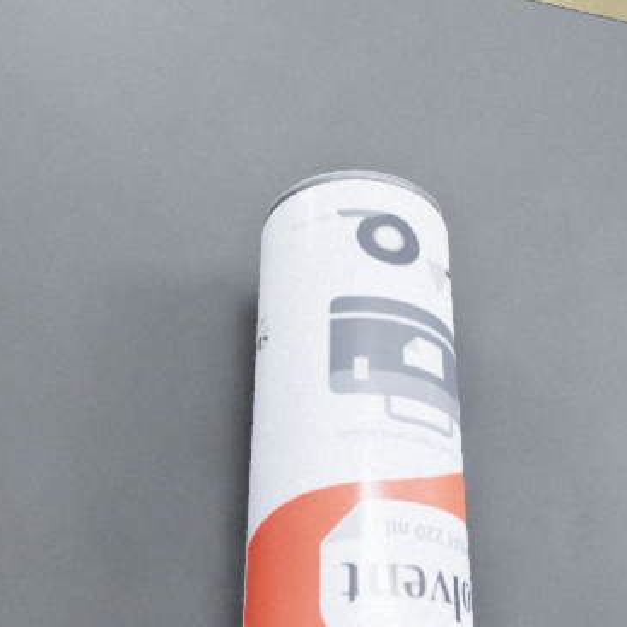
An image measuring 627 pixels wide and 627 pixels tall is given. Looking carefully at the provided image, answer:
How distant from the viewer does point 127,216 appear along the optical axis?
0.277 m

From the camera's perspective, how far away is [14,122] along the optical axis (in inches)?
11.85

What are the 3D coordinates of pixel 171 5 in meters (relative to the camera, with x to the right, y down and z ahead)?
(-0.053, -0.114, 0.331)

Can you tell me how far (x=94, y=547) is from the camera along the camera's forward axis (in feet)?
0.709

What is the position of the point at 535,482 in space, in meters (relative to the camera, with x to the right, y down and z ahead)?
(0.062, 0.048, 0.222)

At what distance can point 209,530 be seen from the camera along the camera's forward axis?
0.714 ft

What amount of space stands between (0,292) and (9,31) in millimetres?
117

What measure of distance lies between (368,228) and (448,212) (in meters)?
0.077

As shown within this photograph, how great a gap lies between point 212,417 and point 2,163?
4.83 inches

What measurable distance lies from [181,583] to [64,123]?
0.171 metres

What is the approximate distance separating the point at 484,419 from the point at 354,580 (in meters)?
0.089

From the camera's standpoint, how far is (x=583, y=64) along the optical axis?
0.310m

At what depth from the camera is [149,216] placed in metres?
0.277

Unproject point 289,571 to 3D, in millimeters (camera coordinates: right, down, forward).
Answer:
(-5, 53, 163)

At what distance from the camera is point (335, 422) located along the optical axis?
177mm

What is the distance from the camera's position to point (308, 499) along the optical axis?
17.0cm

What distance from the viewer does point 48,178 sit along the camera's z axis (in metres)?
0.287
